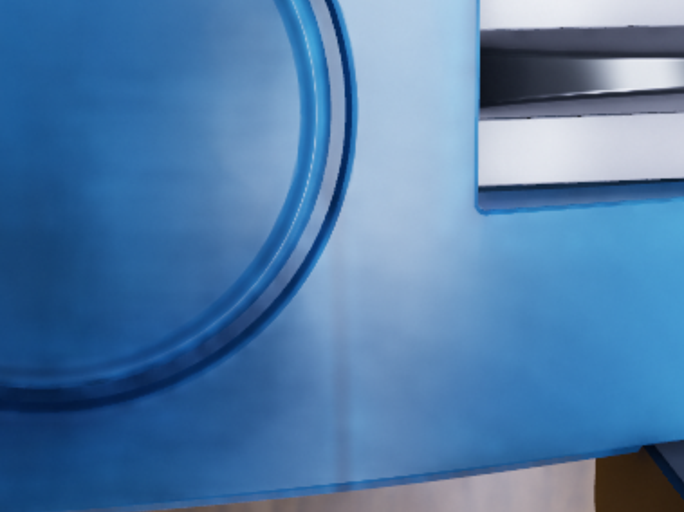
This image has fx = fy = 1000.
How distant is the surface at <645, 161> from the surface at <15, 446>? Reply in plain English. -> About 8.3 centimetres.
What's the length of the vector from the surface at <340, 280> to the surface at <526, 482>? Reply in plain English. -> approx 10.2 centimetres
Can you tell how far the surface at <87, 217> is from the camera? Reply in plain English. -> Estimated at 10.8 centimetres.
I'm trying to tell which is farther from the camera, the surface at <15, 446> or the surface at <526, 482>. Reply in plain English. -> The more distant is the surface at <526, 482>.
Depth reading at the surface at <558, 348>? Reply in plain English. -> It's 12.2 centimetres away.
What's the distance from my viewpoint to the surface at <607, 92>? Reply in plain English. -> The depth is 11.7 centimetres.
